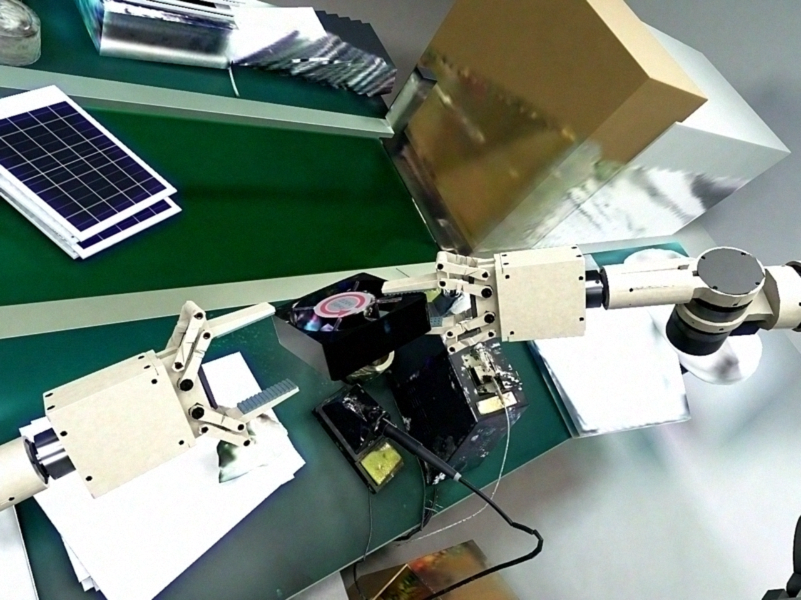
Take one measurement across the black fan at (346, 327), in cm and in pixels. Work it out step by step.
Real size ≈ 14.7 cm
Opposite edges: (290, 351), (426, 293)
Size in the image = √((426 - 290)² + (351 - 293)²) = 148 px
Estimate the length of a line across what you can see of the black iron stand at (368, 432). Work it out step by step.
Real size ≈ 9.3 cm
Opposite edges: (341, 453), (390, 416)
Size in the image = √((390 - 341)² + (453 - 416)²) = 61 px
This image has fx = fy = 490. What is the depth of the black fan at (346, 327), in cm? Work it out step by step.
Distance from the camera = focal length · real size / size in the image = 490 · 14.7 / 148 = 48.7 cm
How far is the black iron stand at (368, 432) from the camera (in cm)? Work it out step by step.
Distance from the camera = focal length · real size / size in the image = 490 · 9.3 / 61 = 74.7 cm
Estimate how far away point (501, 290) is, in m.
0.473
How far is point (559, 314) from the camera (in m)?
0.476
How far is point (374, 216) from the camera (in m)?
1.108
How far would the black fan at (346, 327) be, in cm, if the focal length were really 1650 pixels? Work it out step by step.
Distance from the camera = focal length · real size / size in the image = 1650 · 14.7 / 148 = 163.9 cm
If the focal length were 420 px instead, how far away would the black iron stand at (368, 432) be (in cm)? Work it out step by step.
Distance from the camera = focal length · real size / size in the image = 420 · 9.3 / 61 = 64.0 cm
